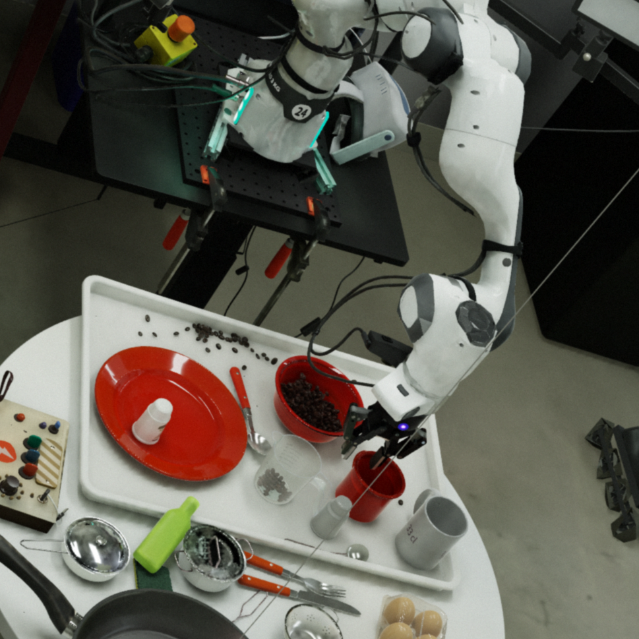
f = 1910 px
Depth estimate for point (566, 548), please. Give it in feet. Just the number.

14

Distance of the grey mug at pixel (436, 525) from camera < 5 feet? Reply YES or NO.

NO

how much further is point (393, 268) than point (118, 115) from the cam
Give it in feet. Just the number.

5

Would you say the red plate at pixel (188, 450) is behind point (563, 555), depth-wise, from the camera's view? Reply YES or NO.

NO

